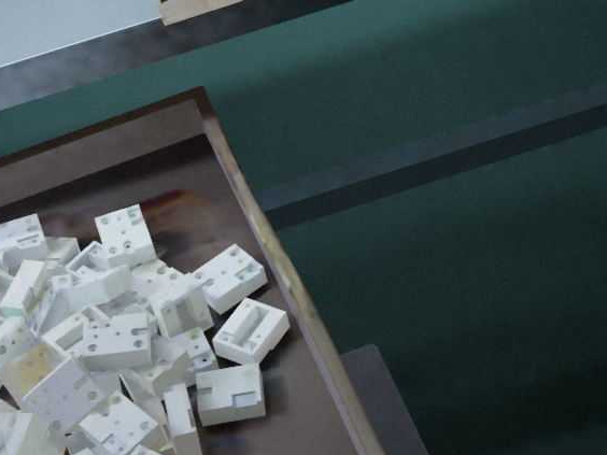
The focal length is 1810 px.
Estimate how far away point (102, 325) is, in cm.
96.5
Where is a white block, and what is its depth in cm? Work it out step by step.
Position in the image: (236, 335)
Edges: (230, 360), (272, 306)
Size in the image = √((272 - 230)² + (360 - 306)²) = 68 px
Actual size ≈ 3.8 cm
Distance from the camera = focal length × actual size / size in the image = 1810 × 3.8 / 68 = 101.1 cm
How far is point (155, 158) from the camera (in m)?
1.123
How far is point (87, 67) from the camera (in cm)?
104.7
